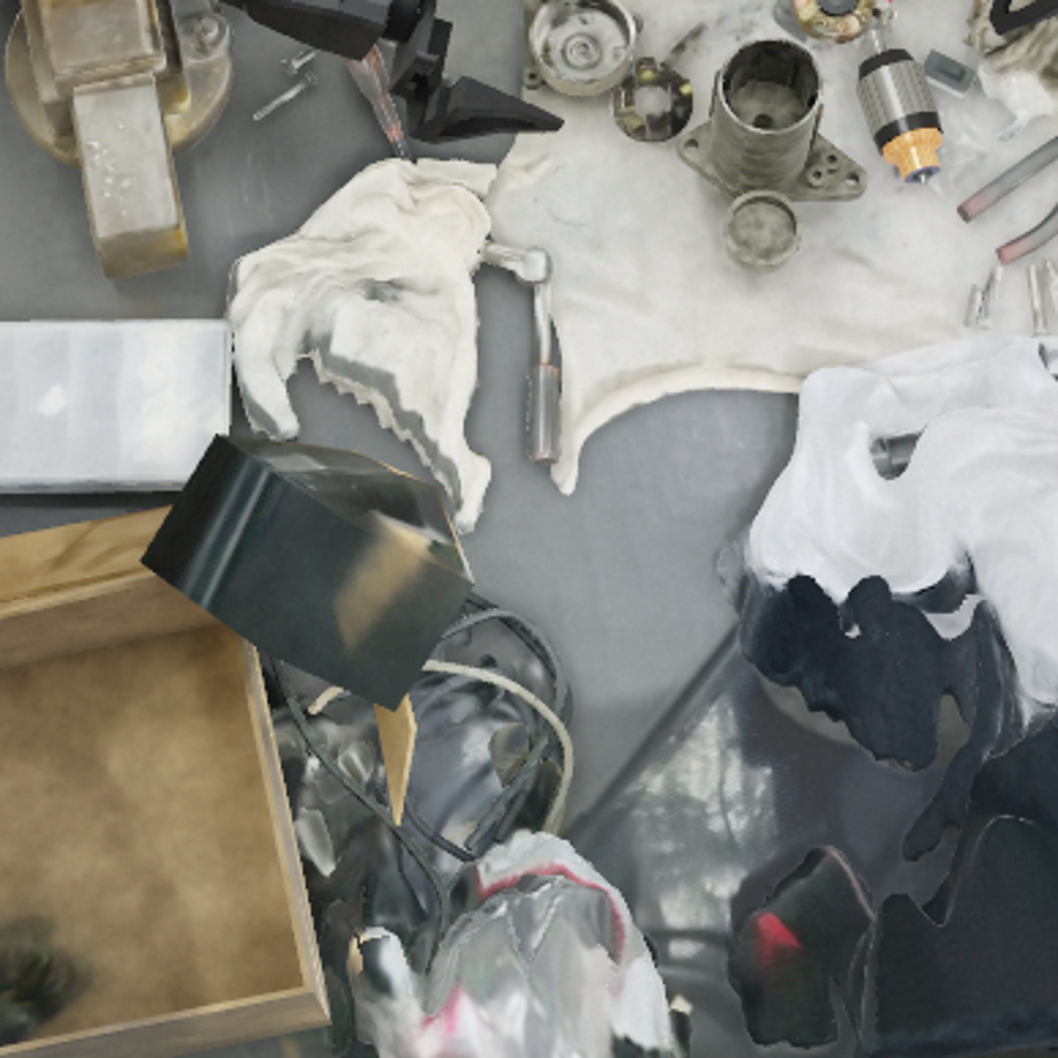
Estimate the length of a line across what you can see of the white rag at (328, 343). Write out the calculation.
Actual size ≈ 15.2 cm
Opposite edges: (234, 342), (473, 346)
Apparent size = √((473 - 234)² + (346 - 342)²) = 239 px
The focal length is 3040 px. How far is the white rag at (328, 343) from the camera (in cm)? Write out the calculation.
Depth = focal length · actual size / apparent size = 3040 · 15.2 / 239 = 193.3 cm
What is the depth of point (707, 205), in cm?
196.1
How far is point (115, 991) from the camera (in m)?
1.823
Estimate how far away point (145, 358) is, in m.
1.920
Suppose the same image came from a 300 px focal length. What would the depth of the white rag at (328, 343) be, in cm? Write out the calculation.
Depth = focal length · actual size / apparent size = 300 · 15.2 / 239 = 19.1 cm
